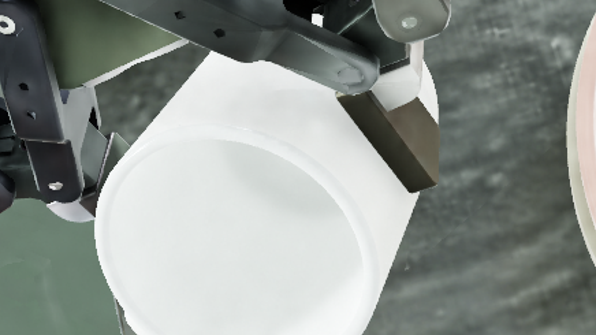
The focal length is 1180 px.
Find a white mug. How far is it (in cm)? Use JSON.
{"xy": [196, 213], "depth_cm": 32.7}
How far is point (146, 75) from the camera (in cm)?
39.1
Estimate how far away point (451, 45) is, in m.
0.379
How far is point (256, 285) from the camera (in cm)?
32.2
